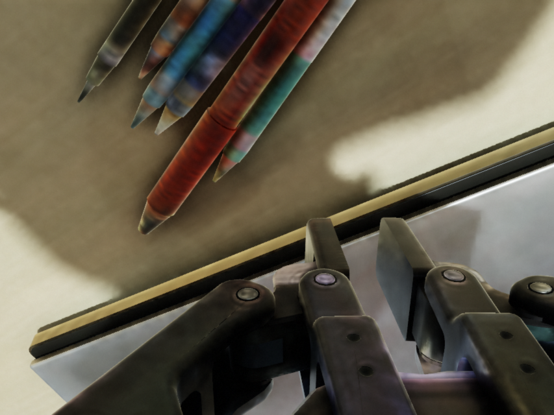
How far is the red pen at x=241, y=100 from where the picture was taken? approximately 18.9 cm
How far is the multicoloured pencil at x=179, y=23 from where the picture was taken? approximately 17.8 cm
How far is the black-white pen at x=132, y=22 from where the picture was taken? approximately 17.7 cm
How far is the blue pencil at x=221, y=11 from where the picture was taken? approximately 17.6 cm
